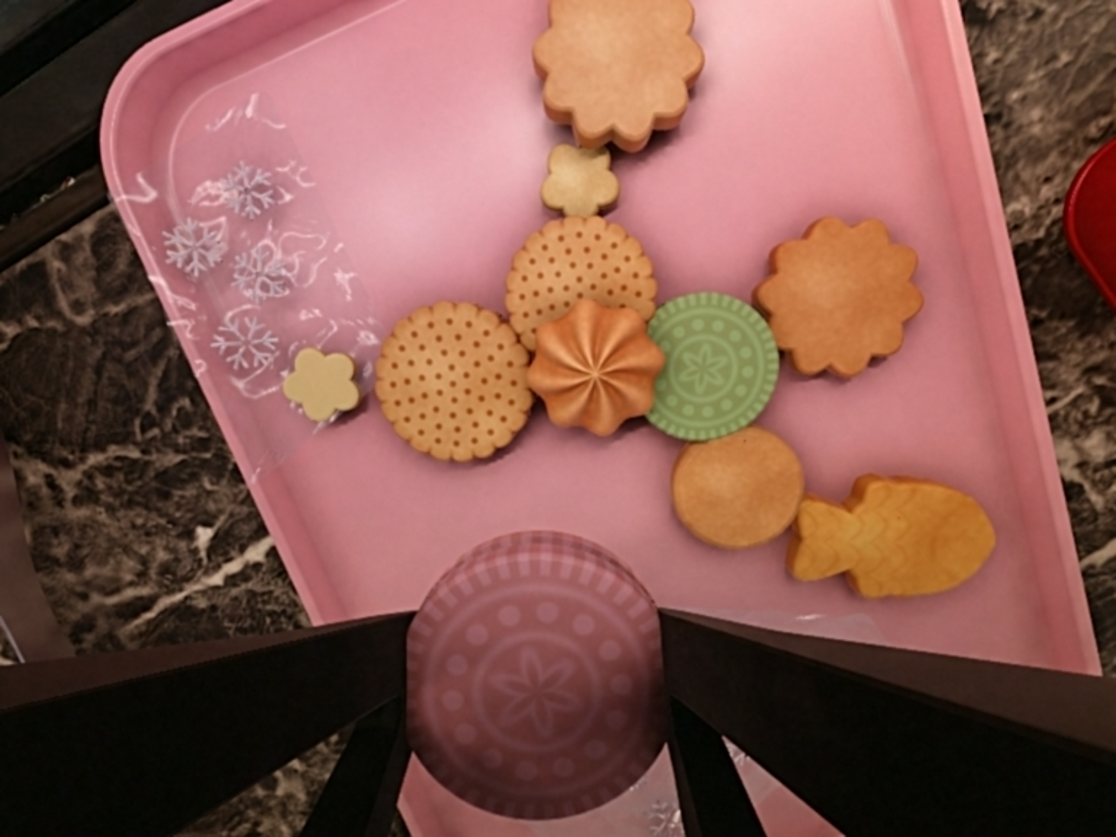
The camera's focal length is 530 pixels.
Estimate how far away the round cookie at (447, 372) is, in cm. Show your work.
Actual span ≈ 4.5 cm
Edges: (404, 318), (505, 444)
Span in the image = √((505 - 404)² + (444 - 318)²) = 161 px
Depth = focal length · actual span / span in the image = 530 · 4.5 / 161 = 14.8 cm
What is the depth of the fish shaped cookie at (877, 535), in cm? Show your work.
Actual span ≈ 5.5 cm
Edges: (793, 529), (995, 545)
Span in the image = √((995 - 793)² + (545 - 529)²) = 203 px
Depth = focal length · actual span / span in the image = 530 · 5.5 / 203 = 14.4 cm
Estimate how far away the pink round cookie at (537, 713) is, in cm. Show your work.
Actual span ≈ 4.1 cm
Edges: (537, 530), (537, 821)
Span in the image = 821 - 530 = 291 px
Depth = focal length · actual span / span in the image = 530 · 4.1 / 291 = 7.5 cm
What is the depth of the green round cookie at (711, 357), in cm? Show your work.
Actual span ≈ 4.0 cm
Edges: (709, 440), (714, 292)
Span in the image = √((714 - 709)² + (440 - 292)²) = 148 px
Depth = focal length · actual span / span in the image = 530 · 4.0 / 148 = 14.3 cm
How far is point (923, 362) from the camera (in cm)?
15.1
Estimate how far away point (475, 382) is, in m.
0.15
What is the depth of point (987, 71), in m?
0.14
